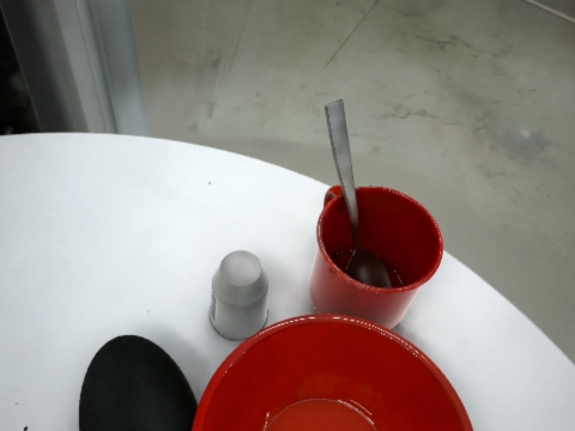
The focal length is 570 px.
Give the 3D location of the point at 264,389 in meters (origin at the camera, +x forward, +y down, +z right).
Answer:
(0.370, 0.114, -0.015)

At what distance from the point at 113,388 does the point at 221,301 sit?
0.291ft

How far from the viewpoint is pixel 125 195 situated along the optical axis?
486 mm

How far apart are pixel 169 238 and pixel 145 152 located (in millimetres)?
98

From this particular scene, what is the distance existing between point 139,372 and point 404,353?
0.17 m

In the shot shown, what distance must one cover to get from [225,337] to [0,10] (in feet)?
1.77

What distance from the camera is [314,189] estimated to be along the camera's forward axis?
510 mm

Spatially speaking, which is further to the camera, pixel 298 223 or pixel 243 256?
pixel 298 223

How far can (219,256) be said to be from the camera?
18.09 inches

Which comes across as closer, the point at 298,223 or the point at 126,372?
the point at 126,372

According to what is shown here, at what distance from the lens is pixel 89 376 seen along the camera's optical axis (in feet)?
1.17

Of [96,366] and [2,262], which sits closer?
[96,366]

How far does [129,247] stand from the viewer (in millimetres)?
457

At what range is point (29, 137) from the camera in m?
0.52

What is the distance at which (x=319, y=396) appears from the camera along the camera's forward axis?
0.38 metres

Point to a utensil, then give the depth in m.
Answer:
[365,267], 0.435 m

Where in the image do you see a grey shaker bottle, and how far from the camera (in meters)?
(248, 305), 0.380 meters

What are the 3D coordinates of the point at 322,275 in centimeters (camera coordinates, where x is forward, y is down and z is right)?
(39.7, 4.2, 2.5)

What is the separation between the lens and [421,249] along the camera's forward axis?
420 millimetres
